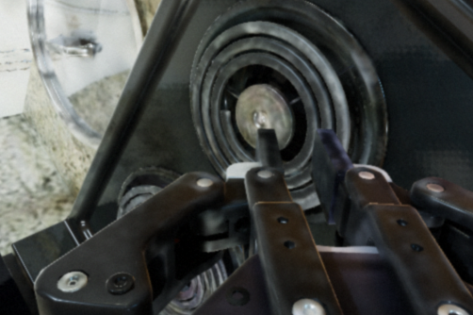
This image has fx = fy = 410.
Q: After a 30 centimetres push forward along its pointing axis, is the end effector still shy of the burner seen at [211, 131]?
A: no
Q: Which direction and how far sideways to align the fingertips with the burner seen at [211, 131]?
A: left: 4.4 centimetres
Q: Camera view: point [210, 19] left or right of the gripper?
A: left
Q: Moving forward 30 centimetres along where it's aimed, does the hand stay short of point [210, 19]?
A: no
